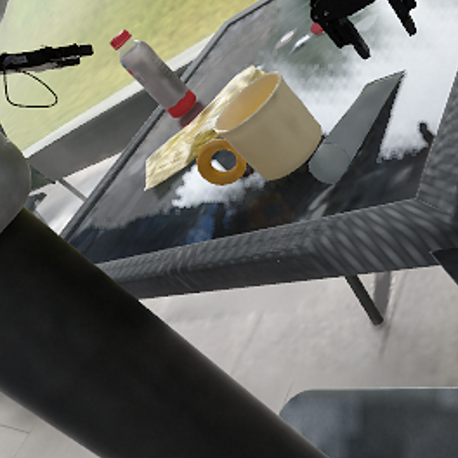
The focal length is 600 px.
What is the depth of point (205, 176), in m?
0.661
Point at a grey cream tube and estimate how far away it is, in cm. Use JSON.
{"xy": [353, 137], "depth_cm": 56.4}
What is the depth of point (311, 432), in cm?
92.2
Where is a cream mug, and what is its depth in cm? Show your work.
Pixel: (281, 144)
Endpoints: (204, 179), (303, 102)
Span in pixels = √((303 - 204)² + (179 - 102)²) = 125 px
Real span ≈ 13.9 cm
Depth = focal length × real span / span in pixels = 600 × 13.9 / 125 = 66.7 cm
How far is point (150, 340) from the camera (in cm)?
53.5
